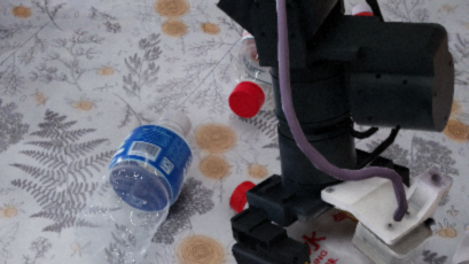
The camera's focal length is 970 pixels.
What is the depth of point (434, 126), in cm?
65.7
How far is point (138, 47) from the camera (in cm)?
101.2
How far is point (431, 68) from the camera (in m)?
0.640
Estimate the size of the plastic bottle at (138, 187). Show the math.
Real size ~ 13.5 cm
Opposite edges: (96, 262), (173, 126)
Apparent size = sqrt((173 - 96)**2 + (262 - 126)**2) = 156 px
